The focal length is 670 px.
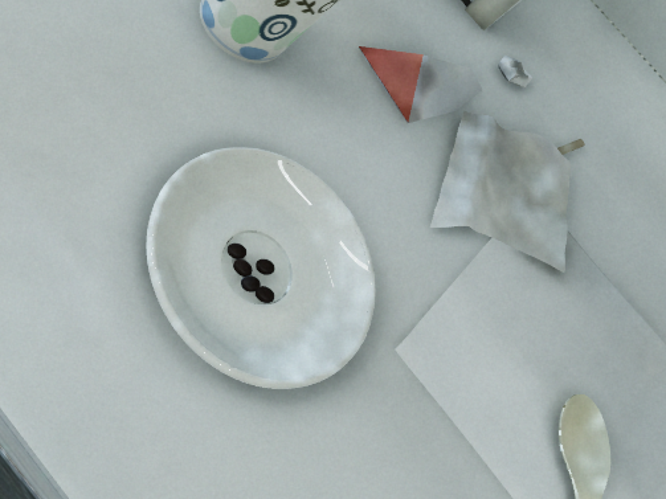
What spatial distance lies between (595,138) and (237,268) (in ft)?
1.110

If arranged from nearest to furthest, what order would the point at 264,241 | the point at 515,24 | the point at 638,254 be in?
the point at 264,241 → the point at 638,254 → the point at 515,24

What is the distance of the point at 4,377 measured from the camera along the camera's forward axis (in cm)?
24.7

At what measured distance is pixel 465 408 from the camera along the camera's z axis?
0.370m

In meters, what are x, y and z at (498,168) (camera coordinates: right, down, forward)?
(0.102, -0.053, 0.456)

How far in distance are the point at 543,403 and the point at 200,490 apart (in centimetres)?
20.9

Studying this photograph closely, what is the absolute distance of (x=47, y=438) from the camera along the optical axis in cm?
24.9

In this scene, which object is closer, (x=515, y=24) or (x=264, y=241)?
(x=264, y=241)

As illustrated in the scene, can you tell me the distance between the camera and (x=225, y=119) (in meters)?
0.356

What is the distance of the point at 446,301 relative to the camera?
392 millimetres

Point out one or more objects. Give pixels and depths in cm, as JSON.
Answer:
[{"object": "white plate", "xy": [272, 209], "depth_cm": 34.5}, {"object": "packet", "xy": [419, 101], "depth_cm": 44.1}, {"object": "cream spoon", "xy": [587, 446], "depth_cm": 40.4}]

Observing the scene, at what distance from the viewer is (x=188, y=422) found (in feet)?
0.933

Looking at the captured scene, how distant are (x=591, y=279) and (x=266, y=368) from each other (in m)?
0.255

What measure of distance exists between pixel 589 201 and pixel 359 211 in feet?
0.657

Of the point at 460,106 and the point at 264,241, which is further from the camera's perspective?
the point at 460,106

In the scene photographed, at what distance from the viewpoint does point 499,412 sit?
382 mm

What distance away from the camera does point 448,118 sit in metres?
0.458

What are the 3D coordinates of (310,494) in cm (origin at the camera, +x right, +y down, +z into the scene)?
(-1.2, 10.8, 30.5)
